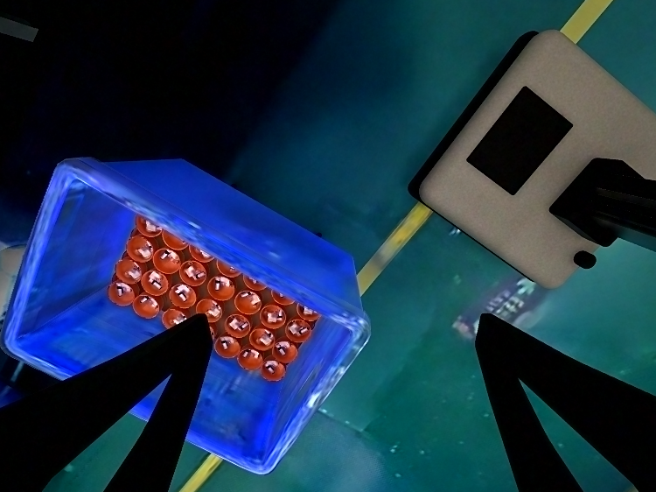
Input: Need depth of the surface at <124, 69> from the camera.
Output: Seen from the camera, the surface at <124, 69> lies at a depth of 37.0 inches.
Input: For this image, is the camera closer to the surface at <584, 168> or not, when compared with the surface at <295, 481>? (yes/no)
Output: yes
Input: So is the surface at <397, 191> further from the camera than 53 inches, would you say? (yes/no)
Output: no
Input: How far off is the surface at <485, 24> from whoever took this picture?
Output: The surface at <485, 24> is at a depth of 33.3 inches.
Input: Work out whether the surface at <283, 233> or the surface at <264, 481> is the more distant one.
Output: Between the surface at <283, 233> and the surface at <264, 481>, the object deeper in the scene is the surface at <264, 481>.
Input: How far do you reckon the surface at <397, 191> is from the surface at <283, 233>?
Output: The straight-line distance between the surface at <397, 191> and the surface at <283, 233> is 18.0 inches.
